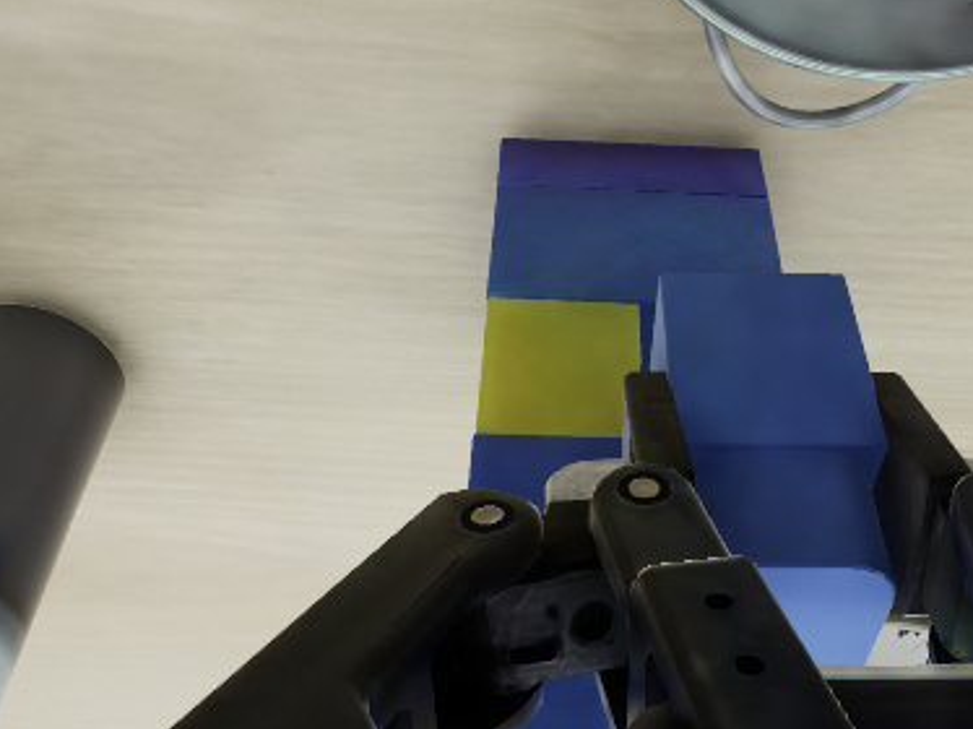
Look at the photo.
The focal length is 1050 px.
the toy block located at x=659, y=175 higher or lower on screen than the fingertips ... higher
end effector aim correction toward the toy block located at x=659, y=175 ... left 0.9 cm / up 2.0 cm
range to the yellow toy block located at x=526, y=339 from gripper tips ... 5.6 cm
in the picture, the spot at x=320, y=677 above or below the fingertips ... below
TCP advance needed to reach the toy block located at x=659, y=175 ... 9.3 cm
